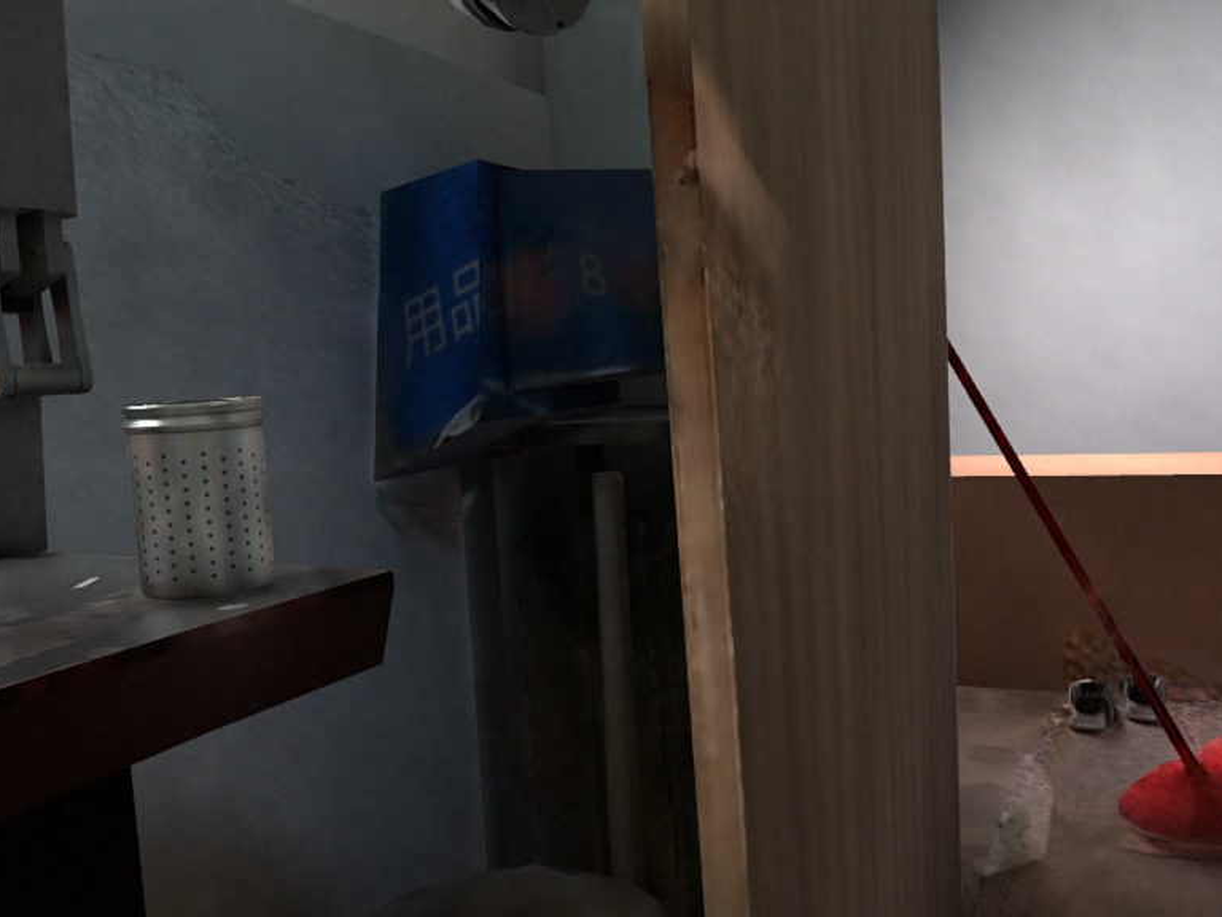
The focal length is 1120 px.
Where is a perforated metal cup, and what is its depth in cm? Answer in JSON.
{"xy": [218, 478], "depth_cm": 30.4}
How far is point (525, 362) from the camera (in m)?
1.22
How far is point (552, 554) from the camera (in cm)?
166.4
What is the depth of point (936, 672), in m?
1.40
